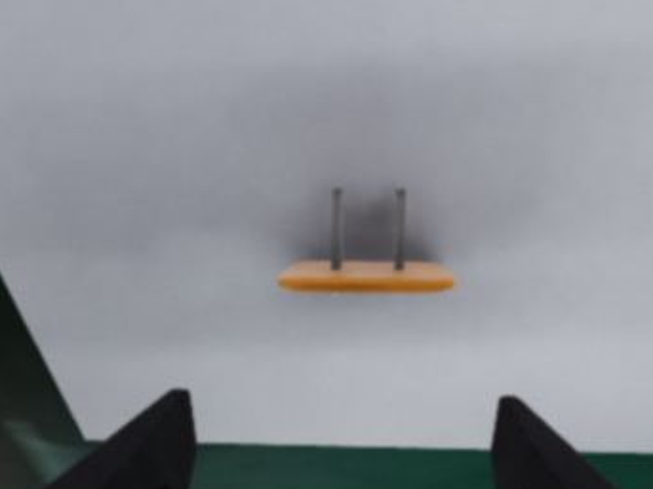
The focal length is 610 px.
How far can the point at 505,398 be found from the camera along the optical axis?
100 mm

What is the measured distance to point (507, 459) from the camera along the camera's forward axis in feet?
0.317

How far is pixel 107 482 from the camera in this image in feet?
0.245

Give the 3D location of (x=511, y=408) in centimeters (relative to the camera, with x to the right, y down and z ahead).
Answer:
(3.0, 2.6, 9.6)

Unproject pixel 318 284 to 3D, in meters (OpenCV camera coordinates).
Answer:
(-0.001, 0.007, 0.106)

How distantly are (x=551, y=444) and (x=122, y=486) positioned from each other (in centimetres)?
5.7

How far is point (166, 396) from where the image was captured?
0.330ft

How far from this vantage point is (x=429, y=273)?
0.114 m

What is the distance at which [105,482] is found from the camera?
0.074 m

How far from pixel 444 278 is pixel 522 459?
0.032 meters

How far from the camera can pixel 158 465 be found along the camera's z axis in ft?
0.297

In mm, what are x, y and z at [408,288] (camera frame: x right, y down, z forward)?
(14, 8, 105)

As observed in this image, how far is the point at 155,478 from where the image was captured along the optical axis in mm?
89

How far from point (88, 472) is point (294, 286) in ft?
0.142

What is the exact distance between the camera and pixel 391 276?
108mm
